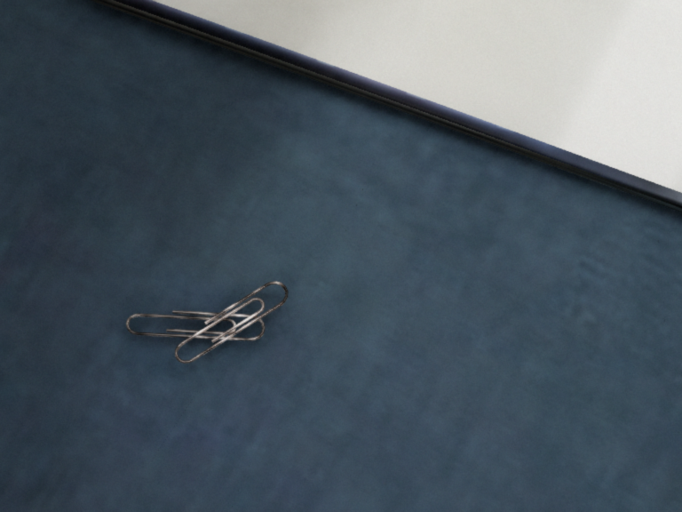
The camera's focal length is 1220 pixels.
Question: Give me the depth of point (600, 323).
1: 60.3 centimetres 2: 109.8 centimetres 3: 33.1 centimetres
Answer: 3

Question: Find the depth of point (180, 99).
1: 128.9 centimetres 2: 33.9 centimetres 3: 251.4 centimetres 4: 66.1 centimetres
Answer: 2

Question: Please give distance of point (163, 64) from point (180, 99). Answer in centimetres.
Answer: 1.2 centimetres

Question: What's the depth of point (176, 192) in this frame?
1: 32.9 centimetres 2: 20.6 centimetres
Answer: 1

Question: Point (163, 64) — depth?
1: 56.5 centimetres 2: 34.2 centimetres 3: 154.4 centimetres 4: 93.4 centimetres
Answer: 2

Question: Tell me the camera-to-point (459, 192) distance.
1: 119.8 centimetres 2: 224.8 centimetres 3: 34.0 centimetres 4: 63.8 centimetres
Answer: 3

